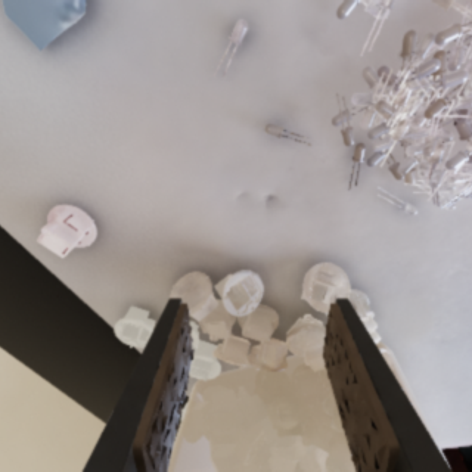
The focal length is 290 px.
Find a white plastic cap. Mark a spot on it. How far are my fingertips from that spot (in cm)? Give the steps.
Where the fingertips would meet: pixel (258, 330), depth ≈ 10.1 cm
White plastic cap: pixel (68, 233), depth ≈ 17.1 cm
Forward = object depth - fingertip depth = 17.1 - 10.1 = 7.0 cm
Right of the fingertips ≈ -11.0 cm
Down from the fingertips ≈ -3.4 cm
Distance = √(forward² + right² + down²) = √(7.0² + (-11.0)² + (-3.4)²) = 13.5 cm
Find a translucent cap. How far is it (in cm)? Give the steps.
Pixel: (235, 294)
Edges: (223, 301), (262, 283)
Span in pixels = √((262 - 223)² + (301 - 283)²) = 43 px
Real span ≈ 2.8 cm
Distance = focal length · real span / span in pixels = 290 · 2.8 / 43 = 18.9 cm
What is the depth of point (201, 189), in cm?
16.4
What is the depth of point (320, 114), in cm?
13.8
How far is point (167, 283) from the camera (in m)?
0.203
